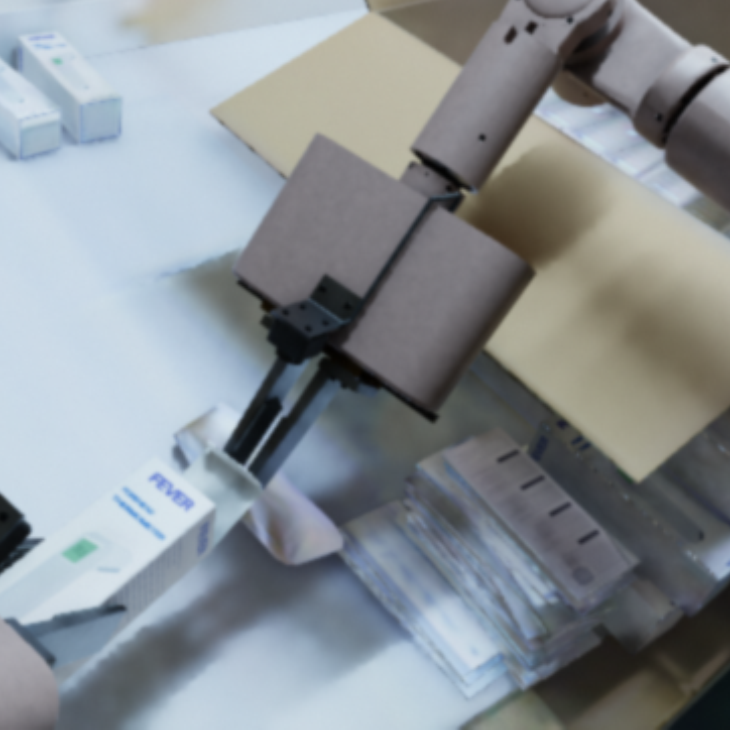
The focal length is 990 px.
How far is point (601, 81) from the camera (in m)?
0.565
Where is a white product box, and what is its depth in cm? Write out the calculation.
Pixel: (150, 537)
Endpoints: (92, 504), (162, 594)
Size in pixels = √((162 - 92)² + (594 - 504)²) = 114 px
Actual size ≈ 6.0 cm
Distance = focal length · actual size / size in pixels = 990 · 6.0 / 114 = 52.1 cm
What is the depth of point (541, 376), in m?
0.590
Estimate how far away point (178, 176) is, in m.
0.988
